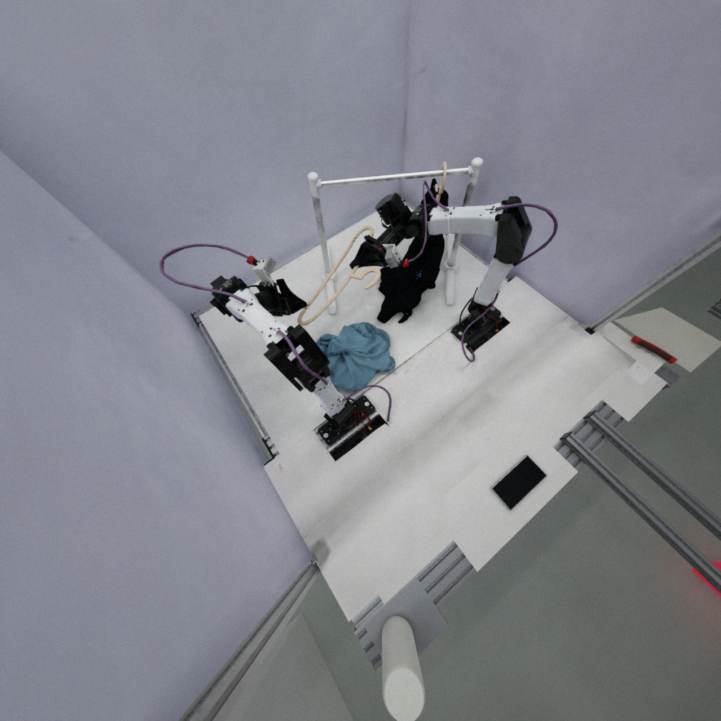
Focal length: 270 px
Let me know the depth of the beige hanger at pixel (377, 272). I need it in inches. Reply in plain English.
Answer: Somewhere near 30.5 inches.
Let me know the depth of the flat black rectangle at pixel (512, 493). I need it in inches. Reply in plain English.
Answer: Somewhere near 31.1 inches.
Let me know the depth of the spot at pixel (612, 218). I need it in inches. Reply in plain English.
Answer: Somewhere near 29.4 inches.
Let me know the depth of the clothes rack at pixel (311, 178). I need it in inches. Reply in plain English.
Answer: Somewhere near 30.6 inches.
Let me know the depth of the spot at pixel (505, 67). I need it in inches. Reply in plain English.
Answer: Somewhere near 29.4 inches.
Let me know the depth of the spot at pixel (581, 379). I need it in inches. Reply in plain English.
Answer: Somewhere near 36.3 inches.
